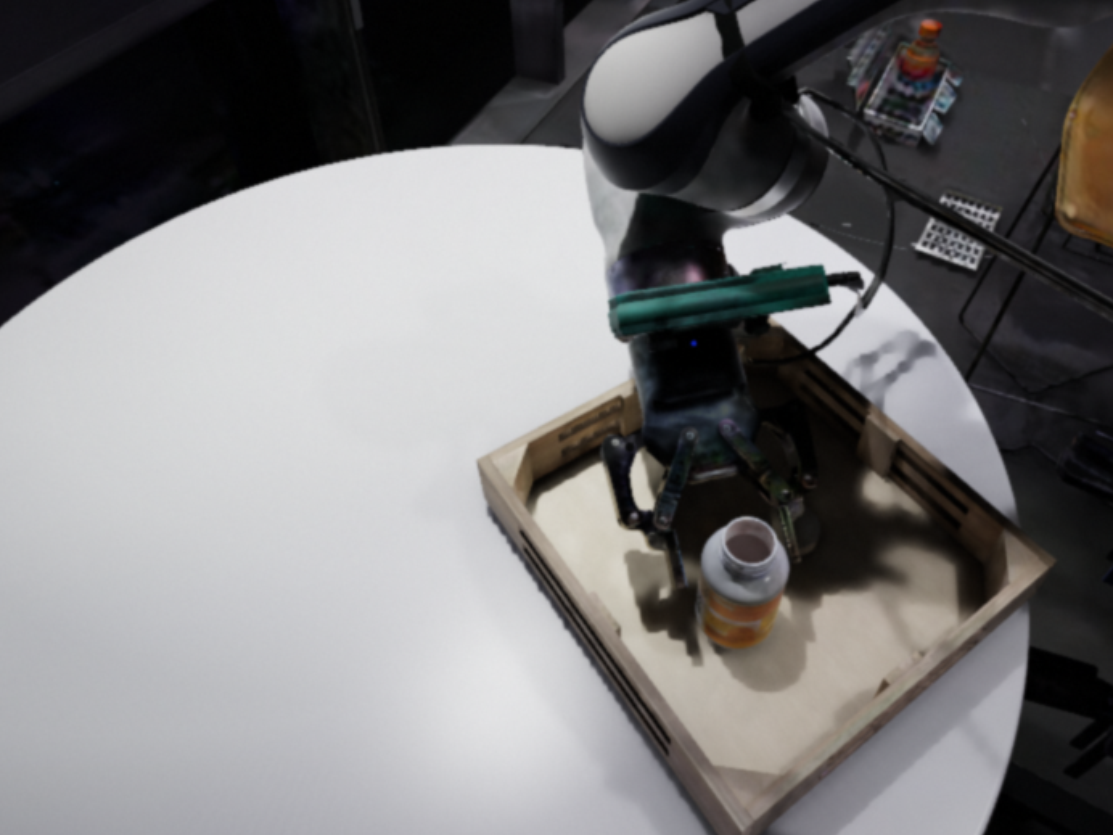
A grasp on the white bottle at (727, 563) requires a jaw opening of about 5 cm.
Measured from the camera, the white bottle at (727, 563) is 52 cm away.
